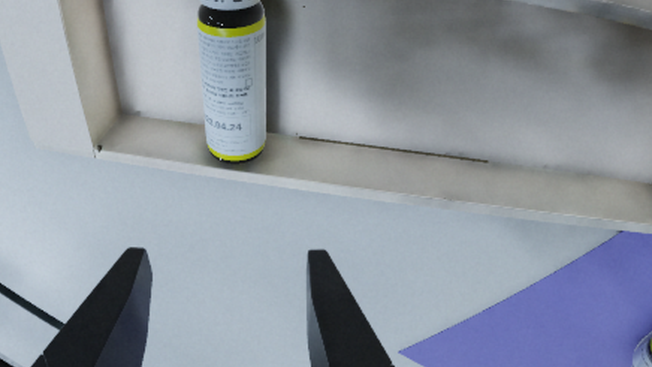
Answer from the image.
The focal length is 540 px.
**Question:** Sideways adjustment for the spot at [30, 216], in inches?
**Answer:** 5.6 in to the left, approximately.

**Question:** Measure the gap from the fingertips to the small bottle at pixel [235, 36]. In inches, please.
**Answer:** Distance is 3.3 in.

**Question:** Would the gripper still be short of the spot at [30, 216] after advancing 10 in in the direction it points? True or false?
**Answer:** false

